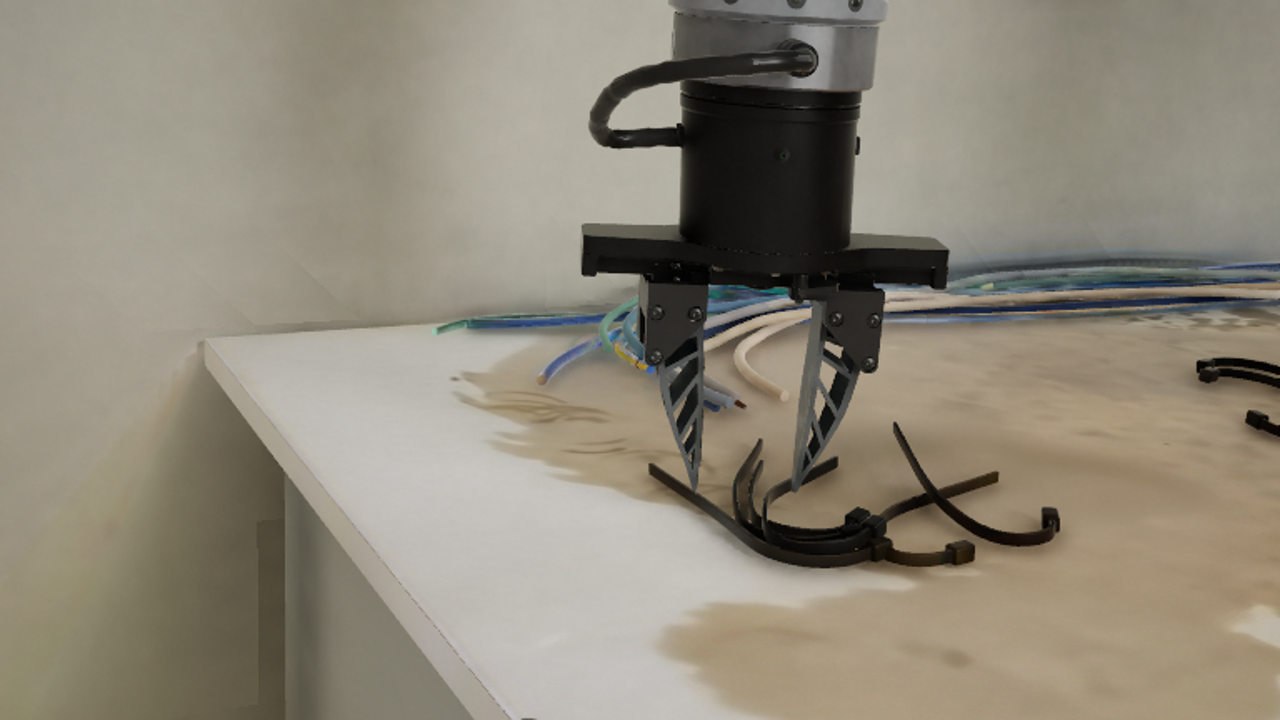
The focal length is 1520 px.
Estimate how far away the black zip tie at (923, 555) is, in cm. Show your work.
Real span: about 3.5 cm
Endpoints: (886, 559), (974, 551)
Apparent span = sqrt((974 - 886)^2 + (559 - 551)^2) = 88 px
Depth = focal length * real span / apparent span = 1520 * 3.5 / 88 = 60.5 cm
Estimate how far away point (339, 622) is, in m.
0.740
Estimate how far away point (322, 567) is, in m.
0.761
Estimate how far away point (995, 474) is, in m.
0.684
